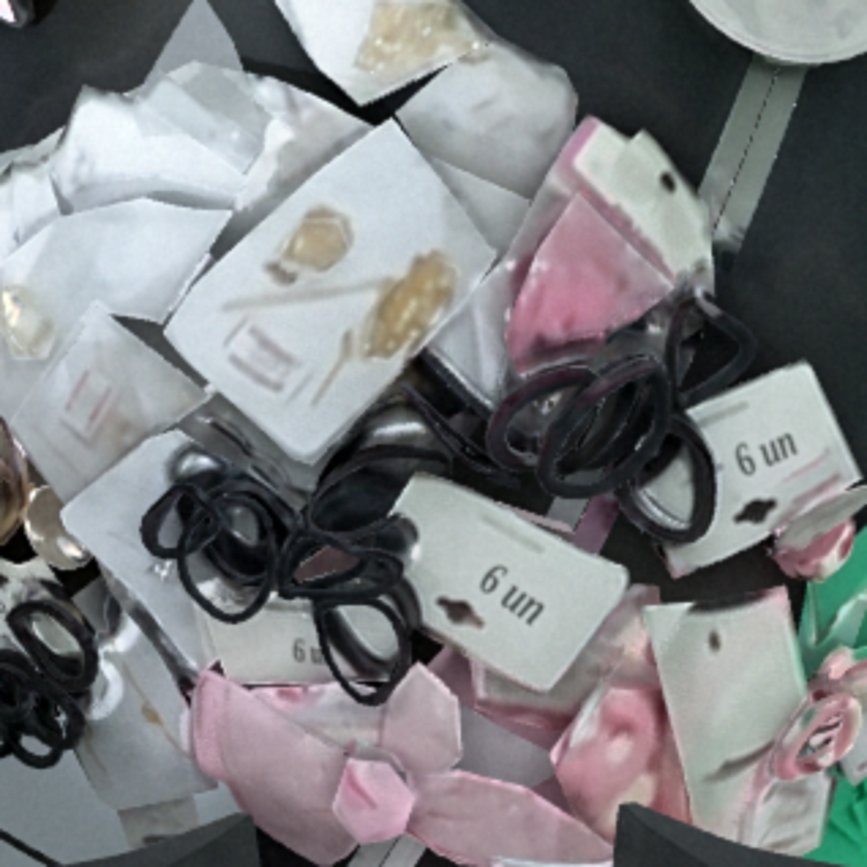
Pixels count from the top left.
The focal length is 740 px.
Input: Longest side of the white jewelry packet seen at x=344, y=260 — how long in cm? Roughly is fine.
Output: 8 centimeters
Input: How far away from the viewer does the pale pink bow seen at x=453, y=786 sit in cm? Roughly is fine.
Output: 18 centimeters
Input: Give your best guess for how wide the white jewelry packet seen at x=344, y=260 is. [cm] Roughly is fine.
Output: 6 centimeters
Input: Tell me the distance from the camera to the white jewelry packet seen at x=344, y=260. [cm] Roughly is fine.
Output: 20 centimeters
Input: Depth estimate for the hair tie card seen at x=543, y=620, please. [cm] Roughly is fine.
Output: 18 centimeters
